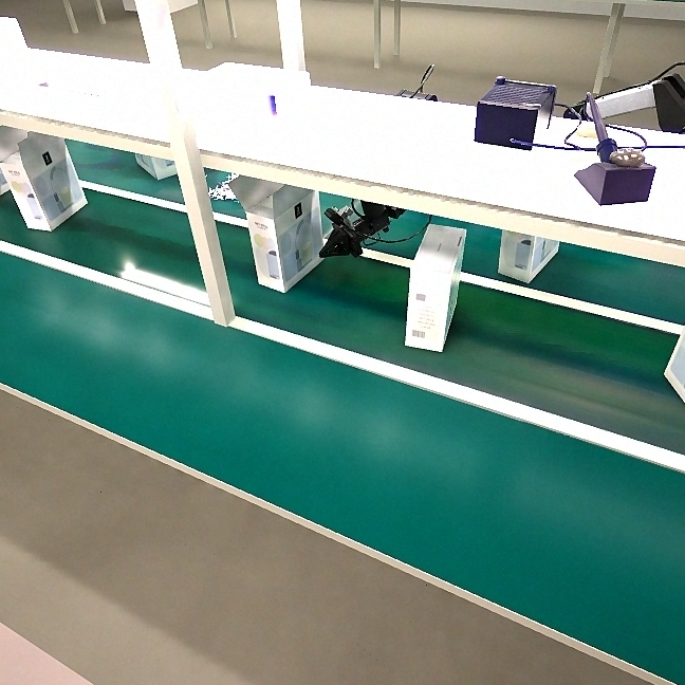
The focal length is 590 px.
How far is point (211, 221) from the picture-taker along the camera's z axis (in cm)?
127.2

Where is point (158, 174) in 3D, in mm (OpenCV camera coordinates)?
(-645, -587, 2063)

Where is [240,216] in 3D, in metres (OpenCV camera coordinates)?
(-0.321, -0.398, 1.850)

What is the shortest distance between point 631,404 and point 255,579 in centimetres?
112.3

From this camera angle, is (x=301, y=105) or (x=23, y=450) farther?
(x=23, y=450)

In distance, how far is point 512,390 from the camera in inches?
48.67

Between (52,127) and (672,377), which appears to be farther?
(52,127)

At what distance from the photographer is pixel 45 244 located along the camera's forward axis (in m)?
1.780

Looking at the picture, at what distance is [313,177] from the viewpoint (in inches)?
42.55

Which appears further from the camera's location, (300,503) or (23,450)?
(23,450)

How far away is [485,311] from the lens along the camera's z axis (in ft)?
4.728

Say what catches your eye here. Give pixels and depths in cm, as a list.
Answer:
- black soldering iron stand (633, 181): 86.3 cm

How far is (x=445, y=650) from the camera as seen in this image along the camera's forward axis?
151.3 centimetres

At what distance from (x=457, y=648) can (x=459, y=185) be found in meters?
1.195

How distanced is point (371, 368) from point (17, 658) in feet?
4.039

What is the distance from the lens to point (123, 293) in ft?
5.130

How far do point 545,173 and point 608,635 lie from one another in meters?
0.725

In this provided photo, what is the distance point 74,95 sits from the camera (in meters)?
1.278
